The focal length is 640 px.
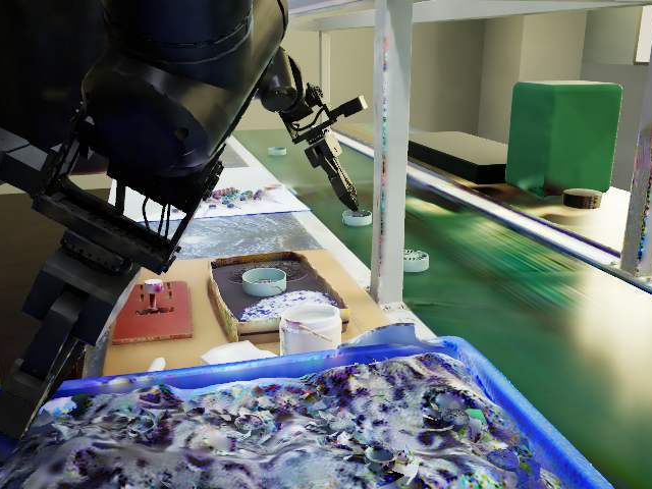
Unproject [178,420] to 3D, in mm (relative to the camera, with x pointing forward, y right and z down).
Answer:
(522, -120, 144)

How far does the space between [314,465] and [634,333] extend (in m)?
0.607

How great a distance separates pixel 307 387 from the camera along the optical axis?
23.73 inches

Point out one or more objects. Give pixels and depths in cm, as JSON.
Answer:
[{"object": "green rectangular block", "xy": [553, 137], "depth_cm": 152.7}, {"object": "shallow tray", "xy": [218, 271], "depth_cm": 103.1}, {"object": "flat black box", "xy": [472, 160], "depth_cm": 178.0}, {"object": "red slotted plate", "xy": [127, 332], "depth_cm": 84.0}]

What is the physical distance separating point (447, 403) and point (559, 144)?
115.2cm

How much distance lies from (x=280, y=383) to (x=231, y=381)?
1.95 inches

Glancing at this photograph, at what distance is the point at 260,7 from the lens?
1.203ft

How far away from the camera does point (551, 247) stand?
4.094 ft

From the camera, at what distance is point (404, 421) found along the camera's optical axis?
0.534 metres

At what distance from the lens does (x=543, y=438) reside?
1.657 ft

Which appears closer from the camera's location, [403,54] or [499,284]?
[403,54]

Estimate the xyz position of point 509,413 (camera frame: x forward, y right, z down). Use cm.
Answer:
(55.3, 15.9, 14.6)

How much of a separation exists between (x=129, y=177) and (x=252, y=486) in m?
0.227

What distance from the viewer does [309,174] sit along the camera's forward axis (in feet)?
6.386

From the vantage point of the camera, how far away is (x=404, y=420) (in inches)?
21.05

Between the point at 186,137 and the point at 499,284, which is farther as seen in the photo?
the point at 499,284

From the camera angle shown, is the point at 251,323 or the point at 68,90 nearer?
the point at 68,90

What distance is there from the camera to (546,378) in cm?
75.7
